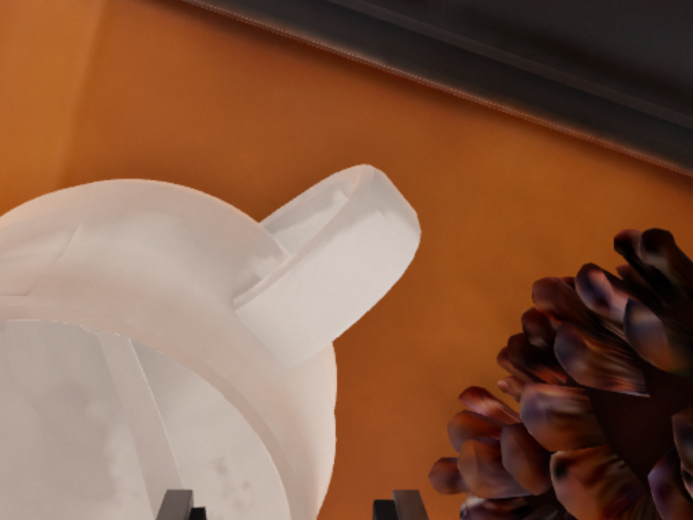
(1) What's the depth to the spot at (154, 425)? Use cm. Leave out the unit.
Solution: 12.6
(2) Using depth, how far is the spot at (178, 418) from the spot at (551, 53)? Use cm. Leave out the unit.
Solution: 13.2
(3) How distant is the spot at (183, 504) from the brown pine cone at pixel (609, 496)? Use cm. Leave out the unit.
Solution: 7.6
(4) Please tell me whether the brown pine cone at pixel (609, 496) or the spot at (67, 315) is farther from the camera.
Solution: brown pine cone at pixel (609, 496)
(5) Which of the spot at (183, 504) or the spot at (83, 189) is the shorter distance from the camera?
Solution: spot at (183, 504)
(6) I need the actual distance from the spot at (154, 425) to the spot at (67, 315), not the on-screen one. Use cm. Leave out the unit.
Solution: 5.1
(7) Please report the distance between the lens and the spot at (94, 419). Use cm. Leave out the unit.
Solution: 16.4
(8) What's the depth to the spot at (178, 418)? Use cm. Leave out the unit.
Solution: 16.9
